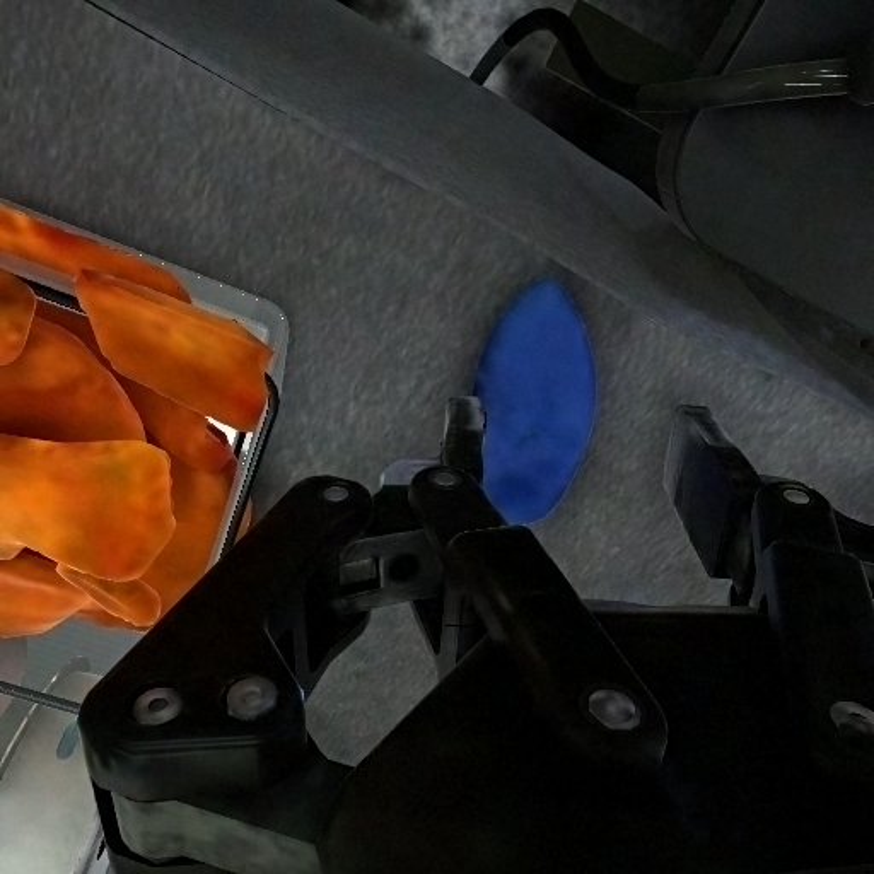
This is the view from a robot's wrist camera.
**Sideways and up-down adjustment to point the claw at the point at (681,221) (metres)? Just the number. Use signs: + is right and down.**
(0.027, -0.046)

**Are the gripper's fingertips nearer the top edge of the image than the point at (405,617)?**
yes

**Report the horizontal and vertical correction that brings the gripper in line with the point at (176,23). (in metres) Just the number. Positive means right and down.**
(-0.090, -0.088)

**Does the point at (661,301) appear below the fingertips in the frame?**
no

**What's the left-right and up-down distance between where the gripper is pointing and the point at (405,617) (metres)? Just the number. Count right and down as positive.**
(-0.042, 0.071)

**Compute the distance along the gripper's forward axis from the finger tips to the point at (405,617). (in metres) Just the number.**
0.019

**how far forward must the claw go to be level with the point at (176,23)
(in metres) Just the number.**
0.027

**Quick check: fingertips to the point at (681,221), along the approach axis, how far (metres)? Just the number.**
0.024

